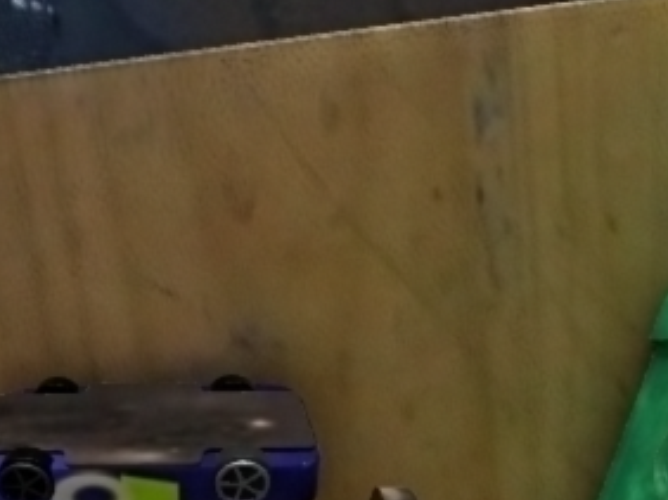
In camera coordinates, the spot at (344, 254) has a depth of 14.4 cm.
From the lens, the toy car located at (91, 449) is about 10.1 cm away.
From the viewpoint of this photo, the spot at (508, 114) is 15.5 cm away.
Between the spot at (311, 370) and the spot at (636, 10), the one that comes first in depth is the spot at (311, 370).
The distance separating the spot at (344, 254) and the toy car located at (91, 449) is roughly 7.0 cm.
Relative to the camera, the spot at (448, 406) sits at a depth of 14.7 cm.
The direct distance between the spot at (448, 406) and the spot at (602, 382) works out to 3.4 cm.
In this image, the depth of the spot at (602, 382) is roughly 15.5 cm.
